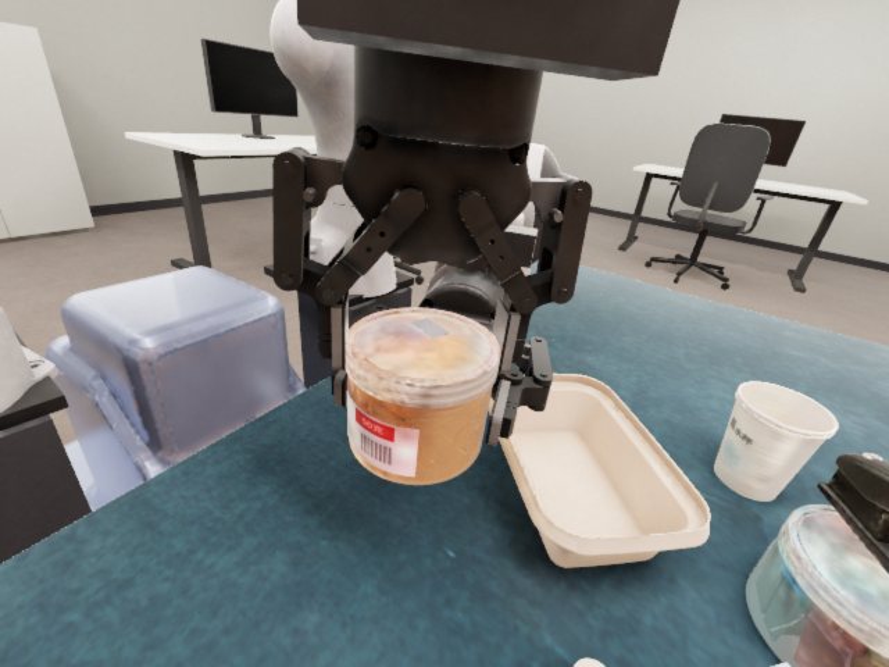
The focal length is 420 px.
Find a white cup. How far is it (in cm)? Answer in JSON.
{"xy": [775, 427], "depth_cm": 34.0}
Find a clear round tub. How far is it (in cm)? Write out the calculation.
Location: (416, 460)
Endpoints: (347, 427), (483, 438)
Size in the image = √((483 − 347)² + (438 − 427)²) = 136 px
Actual size ≈ 7.4 cm
Depth = focal length × actual size / size in the image = 420 × 7.4 / 136 = 22.9 cm
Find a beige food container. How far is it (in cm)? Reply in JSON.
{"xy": [588, 485], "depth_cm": 37.5}
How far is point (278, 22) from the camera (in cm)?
47.1
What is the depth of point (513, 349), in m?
0.22
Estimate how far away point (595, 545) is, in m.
0.26
